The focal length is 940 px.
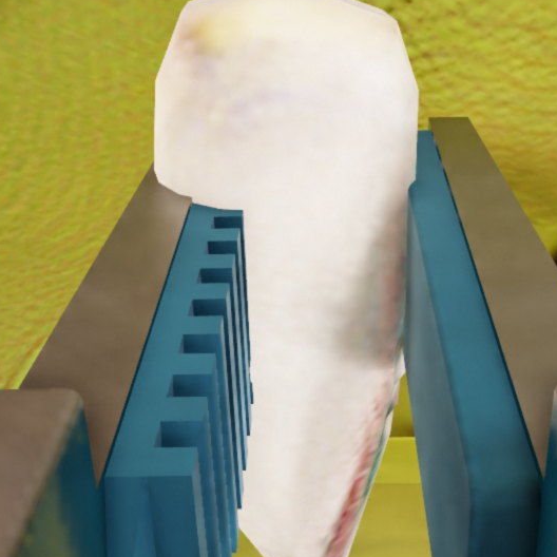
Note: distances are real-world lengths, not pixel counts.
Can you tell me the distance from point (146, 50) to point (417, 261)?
0.306ft

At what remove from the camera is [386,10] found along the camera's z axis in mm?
138

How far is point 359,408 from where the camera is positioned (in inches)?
2.96

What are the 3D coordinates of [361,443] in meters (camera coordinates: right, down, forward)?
(0.007, 0.014, 0.078)

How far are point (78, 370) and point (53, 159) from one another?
12.5cm

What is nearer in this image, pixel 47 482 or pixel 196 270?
pixel 47 482

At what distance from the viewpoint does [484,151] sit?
7.5 cm

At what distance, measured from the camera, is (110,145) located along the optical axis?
16.9cm

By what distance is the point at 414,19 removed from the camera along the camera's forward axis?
14.0 cm

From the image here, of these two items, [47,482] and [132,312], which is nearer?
[47,482]

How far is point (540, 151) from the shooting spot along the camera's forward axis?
6.83 inches

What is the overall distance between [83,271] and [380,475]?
0.077m

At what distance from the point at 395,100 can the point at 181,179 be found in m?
0.016

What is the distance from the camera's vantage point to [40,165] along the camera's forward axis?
0.167 meters

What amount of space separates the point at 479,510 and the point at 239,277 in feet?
0.093

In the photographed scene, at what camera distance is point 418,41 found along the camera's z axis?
146 mm

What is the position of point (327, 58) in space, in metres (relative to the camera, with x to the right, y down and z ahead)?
(0.003, -0.015, 0.065)

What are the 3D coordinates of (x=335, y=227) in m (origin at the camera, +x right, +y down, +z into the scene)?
(0.004, -0.004, 0.068)

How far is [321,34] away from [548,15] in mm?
79

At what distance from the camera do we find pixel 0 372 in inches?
8.44
